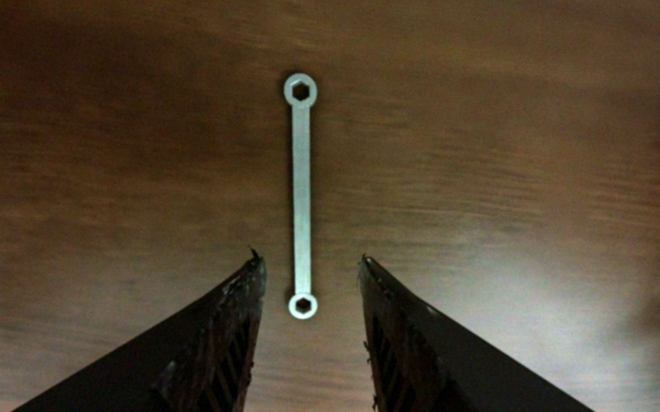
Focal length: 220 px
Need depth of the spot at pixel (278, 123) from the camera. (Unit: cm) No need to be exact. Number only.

15

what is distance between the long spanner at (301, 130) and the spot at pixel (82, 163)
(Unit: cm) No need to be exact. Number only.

15

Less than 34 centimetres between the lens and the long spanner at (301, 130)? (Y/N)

Y

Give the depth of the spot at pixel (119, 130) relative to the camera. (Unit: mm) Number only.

144

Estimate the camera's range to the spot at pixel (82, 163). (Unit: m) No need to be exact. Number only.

0.14

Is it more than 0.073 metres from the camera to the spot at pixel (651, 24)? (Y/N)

Y

